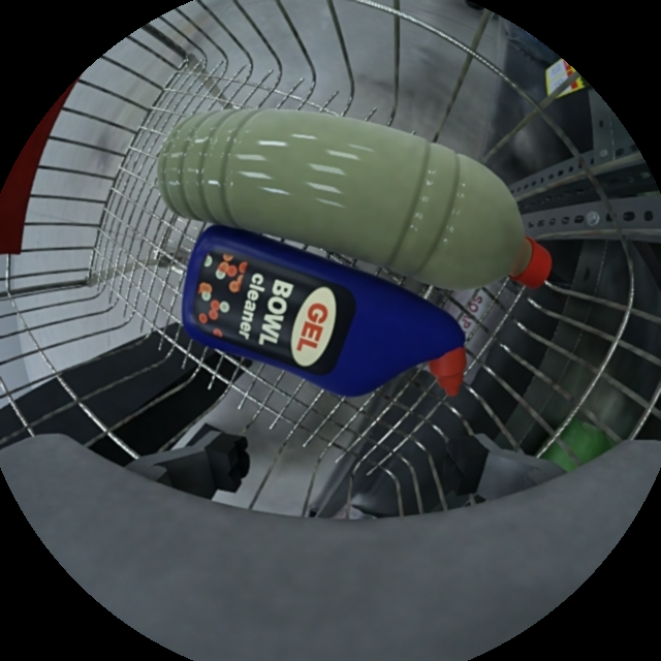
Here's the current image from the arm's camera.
Out of the pale green liquid bottle located at 412,214 and the blue toilet cleaner bottle located at 342,326, which is closer to the end effector?
=> It's the blue toilet cleaner bottle that's closer.
How much approach distance remains between the fingertips and the spot at 199,340? No need to be exact.
=> That'd be 7 cm.
how much do we shift the wrist sideways to center the fingers on the spot at 281,117
No need to be exact.
=> 3 cm to the left, approximately.
Where does the spot at 199,340 sit laterally compared with the fingertips? No need to be exact.
=> From here, 10 cm to the left.
Compute the x-y correction (gripper frame, no approach) needed to point the gripper at the spot at 163,163. No need to be exact.
=> You'd go 10 cm to the left and 14 cm up.
How much higher or lower than the tool line is the spot at 199,340, as seen by the wrist camera? No need to be exact.
=> The spot at 199,340 is 4 cm up.
